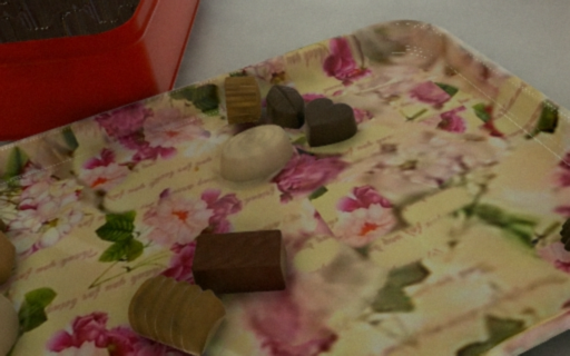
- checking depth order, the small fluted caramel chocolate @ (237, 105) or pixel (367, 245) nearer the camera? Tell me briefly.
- That would be pixel (367, 245).
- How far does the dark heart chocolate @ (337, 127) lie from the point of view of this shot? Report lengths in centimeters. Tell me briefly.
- That's 29.2 cm.
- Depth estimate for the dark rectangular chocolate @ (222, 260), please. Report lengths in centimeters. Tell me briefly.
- It's roughly 22.9 cm from the lens.
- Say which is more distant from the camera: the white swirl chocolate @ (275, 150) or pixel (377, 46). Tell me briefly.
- Pixel (377, 46) is the more distant one.
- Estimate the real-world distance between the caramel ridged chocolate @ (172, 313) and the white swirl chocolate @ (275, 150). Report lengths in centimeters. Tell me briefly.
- Close to 10.1 cm.
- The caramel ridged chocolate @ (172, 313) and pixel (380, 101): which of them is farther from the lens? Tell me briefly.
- Pixel (380, 101) lies farther out.
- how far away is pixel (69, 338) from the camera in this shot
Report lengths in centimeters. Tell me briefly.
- 22.7 cm.
